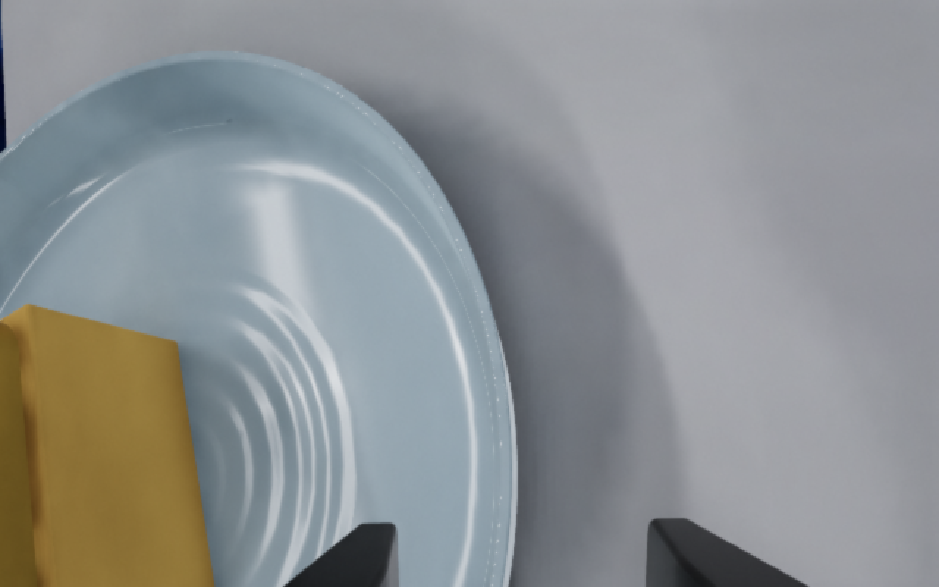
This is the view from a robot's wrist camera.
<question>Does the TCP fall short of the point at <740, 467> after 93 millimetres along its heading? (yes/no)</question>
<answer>no</answer>
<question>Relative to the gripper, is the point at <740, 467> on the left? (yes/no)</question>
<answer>no</answer>
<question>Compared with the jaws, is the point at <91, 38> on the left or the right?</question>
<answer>left</answer>
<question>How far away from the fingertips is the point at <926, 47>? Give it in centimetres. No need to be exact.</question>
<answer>11 centimetres</answer>
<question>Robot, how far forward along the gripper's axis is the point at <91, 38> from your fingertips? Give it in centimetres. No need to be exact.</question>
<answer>18 centimetres</answer>
